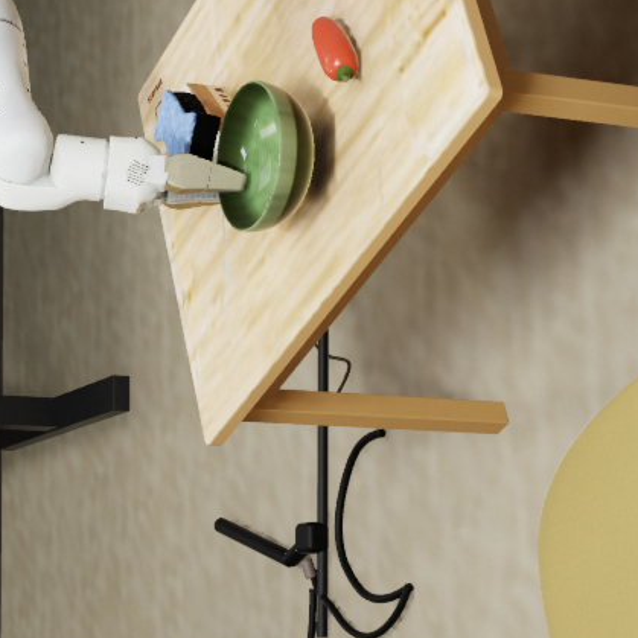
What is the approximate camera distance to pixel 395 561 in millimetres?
3669

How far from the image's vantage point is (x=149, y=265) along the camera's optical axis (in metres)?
4.588

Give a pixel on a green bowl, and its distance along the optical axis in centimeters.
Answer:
[270,156], 298.7 centimeters

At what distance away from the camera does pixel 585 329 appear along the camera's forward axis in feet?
10.649

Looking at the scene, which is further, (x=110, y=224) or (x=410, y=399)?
(x=110, y=224)

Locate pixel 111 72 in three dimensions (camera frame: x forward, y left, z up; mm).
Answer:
(4827, 424, 505)

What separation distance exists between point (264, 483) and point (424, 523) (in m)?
0.552

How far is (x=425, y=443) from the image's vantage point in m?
3.609

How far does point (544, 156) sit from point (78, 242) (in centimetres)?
176.8

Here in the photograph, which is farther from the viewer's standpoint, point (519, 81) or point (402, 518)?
point (402, 518)

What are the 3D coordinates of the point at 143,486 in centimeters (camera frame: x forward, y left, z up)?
(454.4, 33.6, -32.1)

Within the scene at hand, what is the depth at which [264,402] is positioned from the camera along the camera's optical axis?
10.562ft

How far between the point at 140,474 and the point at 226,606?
1.518 feet

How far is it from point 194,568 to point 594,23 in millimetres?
1486

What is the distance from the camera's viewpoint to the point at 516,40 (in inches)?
135.81

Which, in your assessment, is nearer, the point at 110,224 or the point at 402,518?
the point at 402,518

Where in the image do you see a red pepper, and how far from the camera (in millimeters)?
(332,38), 2888 millimeters

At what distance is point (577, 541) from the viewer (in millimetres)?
3045

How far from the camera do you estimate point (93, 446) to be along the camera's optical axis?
15.685 feet
